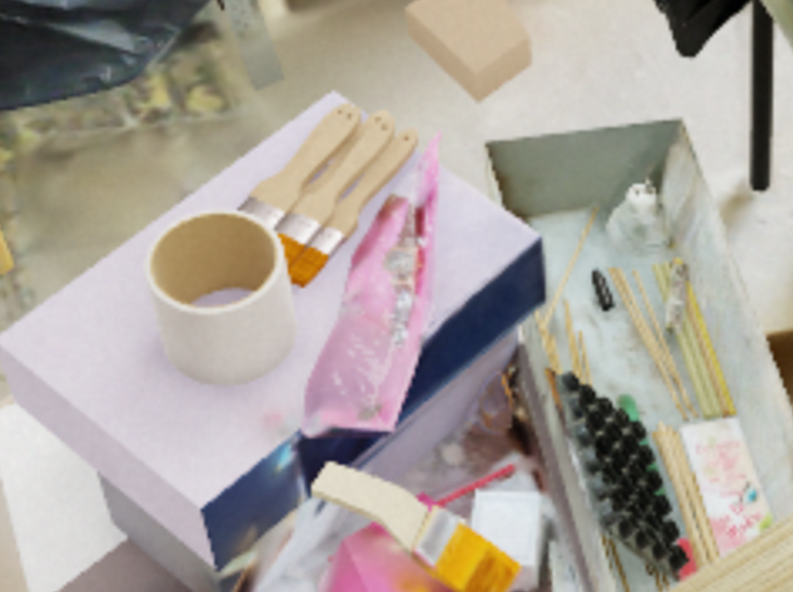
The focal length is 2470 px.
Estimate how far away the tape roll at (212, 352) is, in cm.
154.9
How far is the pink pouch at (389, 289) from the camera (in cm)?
168.3
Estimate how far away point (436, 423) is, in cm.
167.3
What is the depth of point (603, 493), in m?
1.61
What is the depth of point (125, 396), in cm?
155.6
